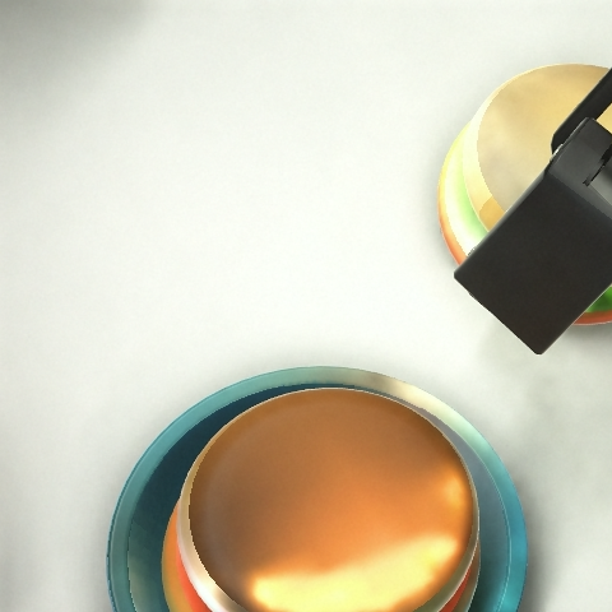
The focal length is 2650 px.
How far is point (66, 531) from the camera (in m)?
0.627
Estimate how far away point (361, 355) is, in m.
0.663
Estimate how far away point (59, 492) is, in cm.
63.1
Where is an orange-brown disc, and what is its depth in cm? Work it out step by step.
Pixel: (284, 463)
Endpoints: (180, 499), (476, 499)
Size in the image = 476 - 180 = 296 px
Actual size ≈ 6.7 cm
Depth = focal length × actual size / size in the image = 2650 × 6.7 / 296 = 60.0 cm
